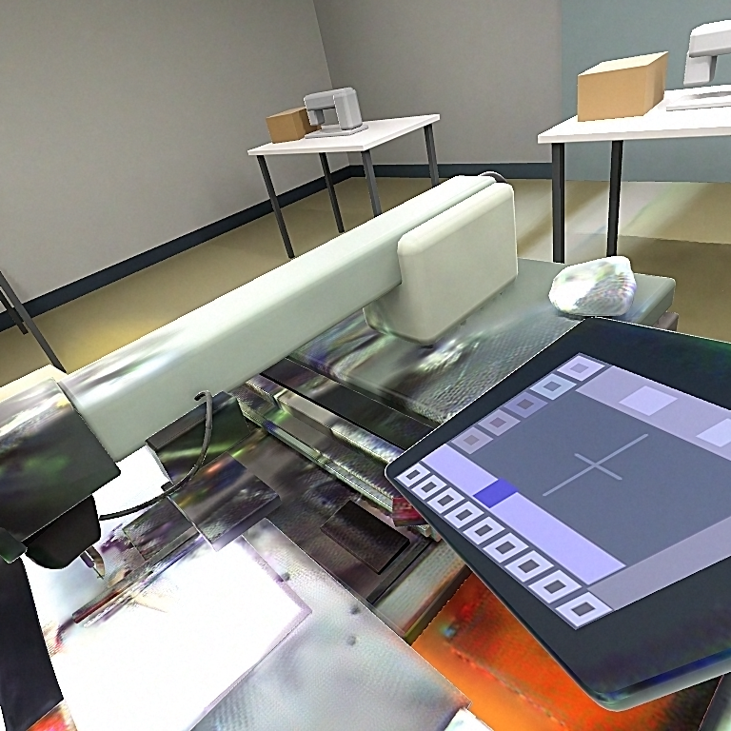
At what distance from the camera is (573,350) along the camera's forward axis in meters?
0.394

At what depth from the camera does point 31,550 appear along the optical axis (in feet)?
1.648

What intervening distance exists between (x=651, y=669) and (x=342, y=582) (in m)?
0.352

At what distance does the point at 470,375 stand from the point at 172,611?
0.477 meters

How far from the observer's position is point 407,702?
0.428 metres

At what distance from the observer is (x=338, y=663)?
18.43 inches

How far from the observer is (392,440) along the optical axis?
0.640m

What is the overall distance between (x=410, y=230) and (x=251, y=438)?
40.4 centimetres

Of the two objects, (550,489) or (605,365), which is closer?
(550,489)

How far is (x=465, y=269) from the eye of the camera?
31.32 inches

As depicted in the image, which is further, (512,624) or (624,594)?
(512,624)

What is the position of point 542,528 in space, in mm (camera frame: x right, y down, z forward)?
(112, 103, 314)

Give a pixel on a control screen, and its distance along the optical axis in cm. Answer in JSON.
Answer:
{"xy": [596, 493], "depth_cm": 31.2}

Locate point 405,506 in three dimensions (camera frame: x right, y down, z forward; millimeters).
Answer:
(34, 120, 421)

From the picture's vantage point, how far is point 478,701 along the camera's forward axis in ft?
1.490

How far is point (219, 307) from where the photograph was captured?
0.612 meters

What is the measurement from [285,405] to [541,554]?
504 mm
